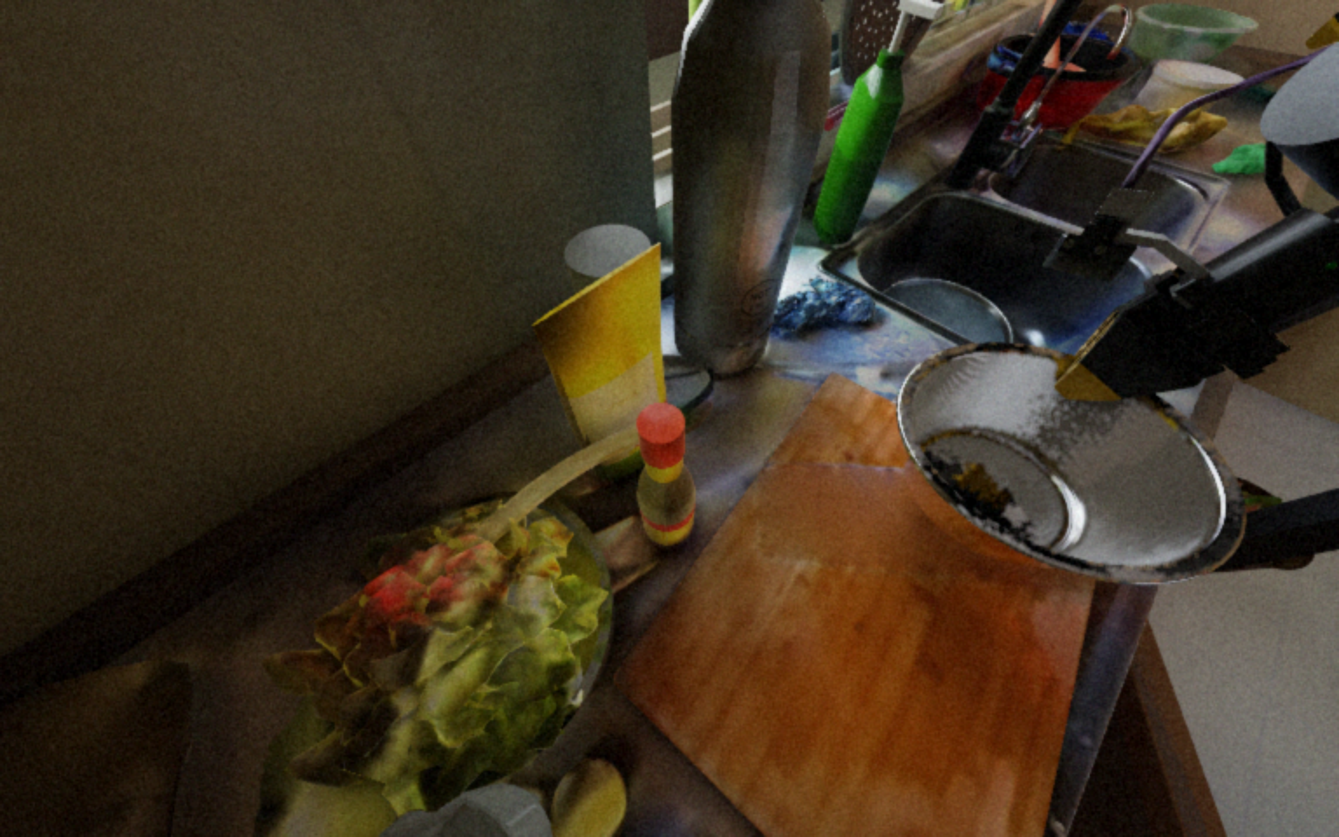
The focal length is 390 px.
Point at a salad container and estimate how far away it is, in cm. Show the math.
Pixel: (485, 579)
Edges: (427, 520), (531, 763)
Apparent size = sqrt((531 - 427)^2 + (763 - 520)^2) = 264 px
Physical size ≈ 16.8 cm
Depth = focal length * physical size / apparent size = 390 * 16.8 / 264 = 24.8 cm
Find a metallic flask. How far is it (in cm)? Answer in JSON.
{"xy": [733, 117], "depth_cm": 26.4}
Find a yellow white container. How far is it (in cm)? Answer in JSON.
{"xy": [605, 328], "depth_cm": 26.0}
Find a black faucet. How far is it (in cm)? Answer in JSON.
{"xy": [966, 166], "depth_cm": 68.4}
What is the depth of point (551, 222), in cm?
41.5
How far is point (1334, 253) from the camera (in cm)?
20.7
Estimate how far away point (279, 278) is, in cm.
29.0
